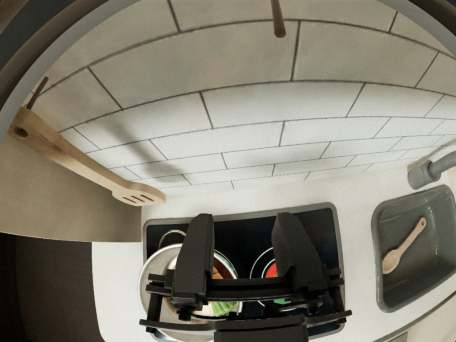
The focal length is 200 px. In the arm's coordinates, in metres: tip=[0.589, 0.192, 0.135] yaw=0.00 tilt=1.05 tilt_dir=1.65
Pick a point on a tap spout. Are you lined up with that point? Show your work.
Tap spout: at (441, 166)
Spot straight below the gripper: (249, 233)
Gap right in the image ~ 0.285 m
Gap up in the image ~ 0.051 m
Image right, in the arm's axes = (cos(yaw), sin(yaw)) = (cos(0.00), sin(0.00)) = (1.000, 0.000)
Image up, in the arm's axes = (-sin(yaw), cos(yaw)) = (0.000, 1.000)
Move = gap right * image right + gap up * image up = 0.285 * (1.000, 0.000) + 0.051 * (0.000, 1.000) = (0.285, 0.051) m
Target = tip + move = (0.589, 0.192) + (0.285, 0.051) = (0.874, 0.243) m
Length of the move = sqrt(0.285**2 + 0.051**2) = 0.290 m
Lined up (within 0.02 m)? 0.290 >= 0.02, so no
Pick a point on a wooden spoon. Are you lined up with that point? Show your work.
Wooden spoon: at (388, 258)
Spot straight below the gripper: (249, 233)
Gap right in the image ~ 0.249 m
Gap up in the image ~ -0.070 m
Image right, in the arm's axes = (cos(yaw), sin(yaw)) = (cos(0.00), sin(0.00)) = (1.000, 0.000)
Image up, in the arm's axes = (-sin(yaw), cos(yaw)) = (0.000, 1.000)
Move = gap right * image right + gap up * image up = 0.249 * (1.000, 0.000) + (-0.070) * (0.000, 1.000) = (0.249, -0.070) m
Target = tip + move = (0.589, 0.192) + (0.249, -0.070) = (0.838, 0.122) m
Length of the move = sqrt(0.249**2 + (-0.070)**2) = 0.259 m
Lined up (within 0.02 m)? 0.259 >= 0.02, so no
